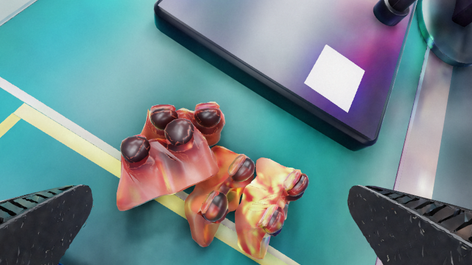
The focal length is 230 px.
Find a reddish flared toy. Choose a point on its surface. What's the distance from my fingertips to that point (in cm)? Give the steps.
Where the fingertips would meet: pixel (220, 172), depth ≈ 10.3 cm
Reddish flared toy: pixel (164, 172), depth ≈ 15.6 cm
Forward = object depth − fingertip depth = 15.6 − 10.3 = 5.3 cm
Right of the fingertips ≈ -3.7 cm
Down from the fingertips ≈ 0.6 cm
Distance = √(forward² + right² + down²) = √(5.3² + (-3.7)² + 0.6²) = 6.5 cm
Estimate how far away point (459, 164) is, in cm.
26.1
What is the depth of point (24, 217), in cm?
5.7
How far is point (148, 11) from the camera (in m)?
0.246
